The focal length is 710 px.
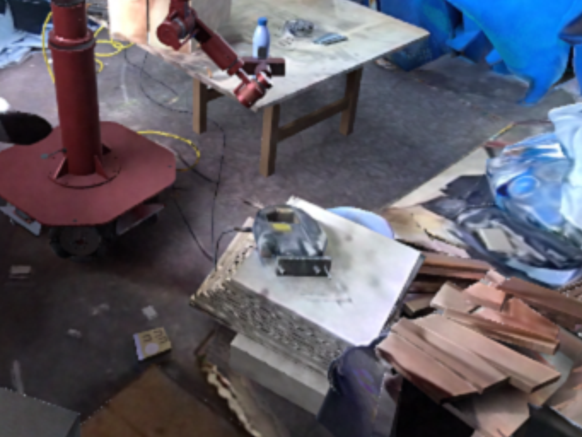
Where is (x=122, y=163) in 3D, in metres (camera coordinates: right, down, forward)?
(-0.588, -0.193, 2.450)

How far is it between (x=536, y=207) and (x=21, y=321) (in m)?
1.845

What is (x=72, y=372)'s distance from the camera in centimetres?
203.8

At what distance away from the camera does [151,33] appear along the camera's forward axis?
2.537 meters

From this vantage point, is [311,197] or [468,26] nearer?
[311,197]

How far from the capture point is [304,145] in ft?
10.136

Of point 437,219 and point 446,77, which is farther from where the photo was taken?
point 446,77

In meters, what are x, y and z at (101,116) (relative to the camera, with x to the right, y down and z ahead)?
(-0.847, -0.453, 3.133)

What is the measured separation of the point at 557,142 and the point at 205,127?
1.483 meters

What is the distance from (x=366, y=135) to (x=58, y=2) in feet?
5.210

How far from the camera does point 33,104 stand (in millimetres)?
3163

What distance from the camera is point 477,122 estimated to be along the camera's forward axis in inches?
133.37

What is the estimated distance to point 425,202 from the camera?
284.0 cm

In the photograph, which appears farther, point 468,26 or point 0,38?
point 468,26

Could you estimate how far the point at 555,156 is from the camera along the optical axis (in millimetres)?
2820

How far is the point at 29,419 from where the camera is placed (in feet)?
3.366

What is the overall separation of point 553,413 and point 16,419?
1.040 m
